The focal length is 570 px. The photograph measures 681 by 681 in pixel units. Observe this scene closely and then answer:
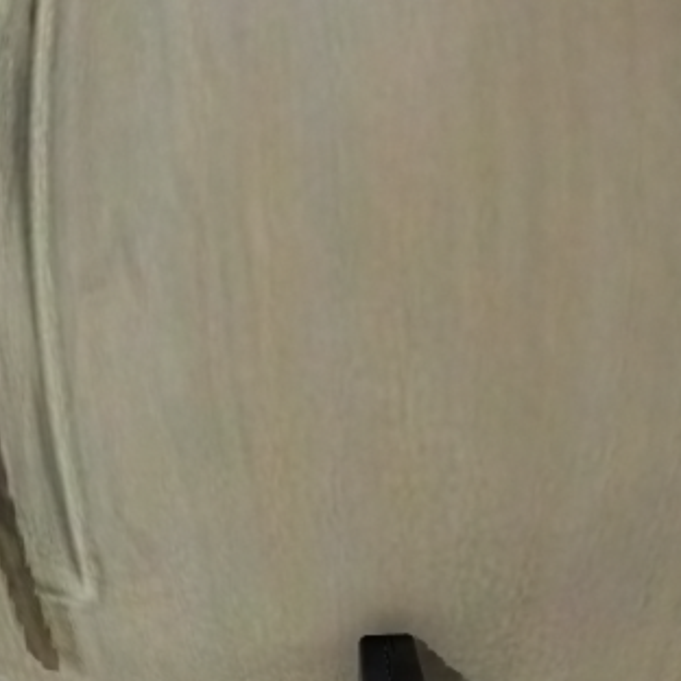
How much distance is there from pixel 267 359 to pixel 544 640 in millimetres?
82

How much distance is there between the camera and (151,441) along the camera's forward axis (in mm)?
113

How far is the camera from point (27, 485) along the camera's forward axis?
0.12 m

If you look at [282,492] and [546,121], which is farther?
[282,492]

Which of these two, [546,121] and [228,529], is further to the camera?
[228,529]

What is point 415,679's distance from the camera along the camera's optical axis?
8.5 centimetres

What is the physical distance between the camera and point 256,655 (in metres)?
0.12

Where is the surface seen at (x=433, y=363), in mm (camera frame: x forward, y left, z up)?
(98, -16, -4)

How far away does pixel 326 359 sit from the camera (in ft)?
0.33

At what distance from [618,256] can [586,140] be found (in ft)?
0.07

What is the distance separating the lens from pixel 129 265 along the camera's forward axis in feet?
0.35

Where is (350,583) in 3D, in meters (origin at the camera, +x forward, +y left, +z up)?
(0.110, -0.002, -0.050)

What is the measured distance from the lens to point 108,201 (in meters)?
0.10

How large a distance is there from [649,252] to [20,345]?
0.13m

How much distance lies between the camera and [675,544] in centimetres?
9.3

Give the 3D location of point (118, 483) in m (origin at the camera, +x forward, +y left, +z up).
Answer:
(0.117, 0.049, -0.031)

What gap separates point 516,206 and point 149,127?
69 millimetres

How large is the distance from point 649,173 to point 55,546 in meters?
0.15

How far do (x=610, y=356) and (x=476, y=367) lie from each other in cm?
2.4

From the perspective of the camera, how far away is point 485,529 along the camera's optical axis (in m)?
0.10

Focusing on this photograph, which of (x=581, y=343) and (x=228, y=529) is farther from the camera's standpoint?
(x=228, y=529)
